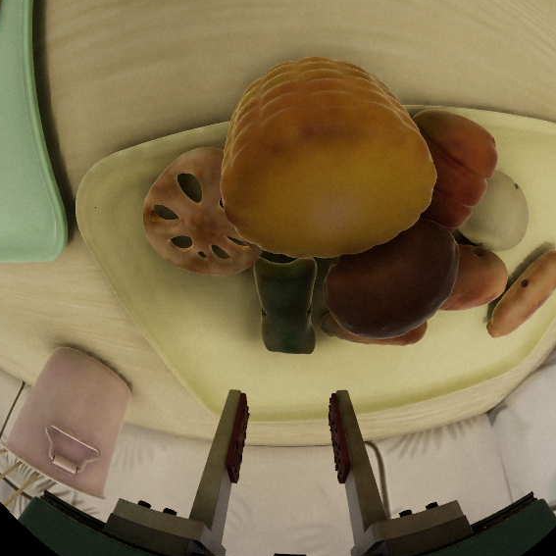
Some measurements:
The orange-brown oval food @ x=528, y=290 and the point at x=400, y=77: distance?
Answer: about 13.1 cm
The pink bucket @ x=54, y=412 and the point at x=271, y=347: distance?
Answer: about 17.7 cm
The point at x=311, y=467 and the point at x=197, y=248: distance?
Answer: about 31.3 cm
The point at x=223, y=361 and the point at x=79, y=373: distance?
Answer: about 12.7 cm
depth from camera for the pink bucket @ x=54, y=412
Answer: about 13.3 cm
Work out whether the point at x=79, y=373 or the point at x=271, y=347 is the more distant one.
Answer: the point at x=79, y=373
